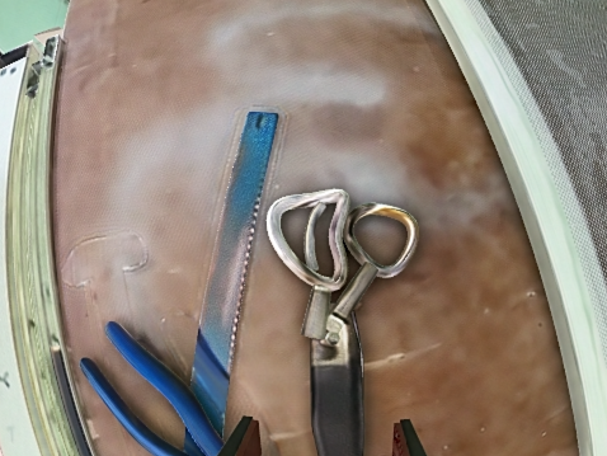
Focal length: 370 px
Are the gripper fingertips closer than 0.5 meters to the grey mesh screen at (563,13)? (yes/no)
=> Yes
the scissors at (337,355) or the blue handled pliers at (177,388) closer to fingers
=> The scissors
In gripper terms, how much left/right and up/down until the tool tip points at the spot at (208,308)?
=> 0.083 meters left; 0.042 meters up
Where does the blue hacksaw blade sit laterally compared with the fingertips?
=> 0.071 meters left
What forward advance puts the fingertips level with the blue hacksaw blade?
=> About 0.085 meters
What's the horizontal offset of the spot at (179,381) from the tool tip in this view?
=> 0.100 meters left
